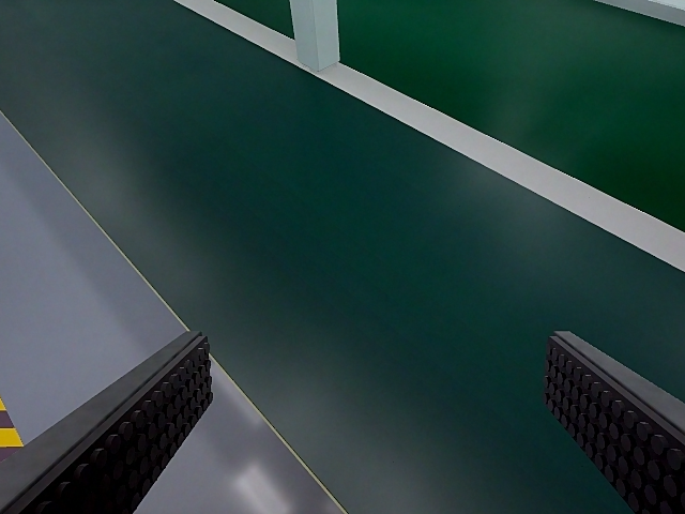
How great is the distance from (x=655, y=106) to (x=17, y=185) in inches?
75.61

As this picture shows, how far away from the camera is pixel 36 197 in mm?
1553

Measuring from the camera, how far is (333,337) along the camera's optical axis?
0.964 feet

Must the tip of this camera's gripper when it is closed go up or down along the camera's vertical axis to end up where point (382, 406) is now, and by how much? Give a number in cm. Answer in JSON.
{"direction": "down", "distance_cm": 6.5}

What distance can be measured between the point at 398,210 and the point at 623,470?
300 mm

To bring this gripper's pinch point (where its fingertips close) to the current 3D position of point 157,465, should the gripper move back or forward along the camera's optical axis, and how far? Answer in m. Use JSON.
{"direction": "back", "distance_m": 0.046}

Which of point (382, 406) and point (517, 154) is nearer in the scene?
point (382, 406)

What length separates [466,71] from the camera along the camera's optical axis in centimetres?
54.4

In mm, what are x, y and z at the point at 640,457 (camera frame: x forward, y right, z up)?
(73, 54, -36)

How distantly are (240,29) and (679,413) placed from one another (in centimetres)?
66.5

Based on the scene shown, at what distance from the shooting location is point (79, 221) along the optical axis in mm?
1469

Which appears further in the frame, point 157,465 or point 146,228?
point 146,228

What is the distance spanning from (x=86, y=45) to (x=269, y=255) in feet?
1.552

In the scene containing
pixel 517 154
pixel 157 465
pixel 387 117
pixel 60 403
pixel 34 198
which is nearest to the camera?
pixel 157 465

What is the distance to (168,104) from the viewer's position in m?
0.488

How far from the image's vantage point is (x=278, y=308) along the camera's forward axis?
311 mm

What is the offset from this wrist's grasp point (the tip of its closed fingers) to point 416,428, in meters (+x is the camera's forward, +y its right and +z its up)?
(0.118, 0.035, -0.076)

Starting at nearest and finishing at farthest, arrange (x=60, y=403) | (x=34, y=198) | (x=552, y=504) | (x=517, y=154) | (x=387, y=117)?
(x=552, y=504) → (x=517, y=154) → (x=387, y=117) → (x=60, y=403) → (x=34, y=198)

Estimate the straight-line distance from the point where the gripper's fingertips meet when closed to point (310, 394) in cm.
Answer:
15.1

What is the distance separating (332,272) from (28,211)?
1608mm

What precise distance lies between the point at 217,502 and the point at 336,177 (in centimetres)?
83.7

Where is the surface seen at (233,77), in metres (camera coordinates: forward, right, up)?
(0.519, -0.132, 0.219)

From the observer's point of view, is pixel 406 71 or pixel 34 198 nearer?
pixel 406 71

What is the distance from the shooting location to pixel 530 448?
9.51 inches

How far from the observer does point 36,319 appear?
4.041ft

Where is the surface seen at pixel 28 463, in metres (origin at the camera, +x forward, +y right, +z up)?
(0.064, -0.046, -0.030)

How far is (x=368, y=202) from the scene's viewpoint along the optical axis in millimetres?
374
